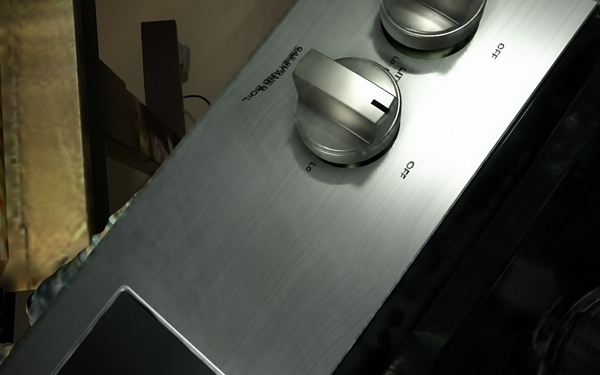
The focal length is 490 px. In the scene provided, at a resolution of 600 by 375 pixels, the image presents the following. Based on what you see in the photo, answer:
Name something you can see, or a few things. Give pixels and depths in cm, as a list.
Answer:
- range knob (351, 100): 20.6 cm

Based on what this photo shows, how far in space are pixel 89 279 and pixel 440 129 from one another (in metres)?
0.19

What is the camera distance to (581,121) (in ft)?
0.71

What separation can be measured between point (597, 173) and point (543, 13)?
92 millimetres

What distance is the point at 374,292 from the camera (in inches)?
8.82

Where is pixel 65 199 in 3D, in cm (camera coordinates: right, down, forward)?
(-20.4, 1.1, 42.8)

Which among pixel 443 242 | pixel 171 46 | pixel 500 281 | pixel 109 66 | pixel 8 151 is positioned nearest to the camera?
pixel 443 242

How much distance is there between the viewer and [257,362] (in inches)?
8.87

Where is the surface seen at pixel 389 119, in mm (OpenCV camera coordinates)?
(39, -29, 212)

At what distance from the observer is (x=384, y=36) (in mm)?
256

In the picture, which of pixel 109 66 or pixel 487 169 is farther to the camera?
pixel 109 66

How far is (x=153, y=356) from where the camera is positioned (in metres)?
0.23

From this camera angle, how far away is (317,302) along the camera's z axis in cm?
22.7

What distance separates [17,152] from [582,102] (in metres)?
0.43

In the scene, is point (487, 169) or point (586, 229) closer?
point (487, 169)

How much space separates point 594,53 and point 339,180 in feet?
0.46

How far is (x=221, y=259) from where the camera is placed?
241 mm

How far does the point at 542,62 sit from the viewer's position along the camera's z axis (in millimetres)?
238
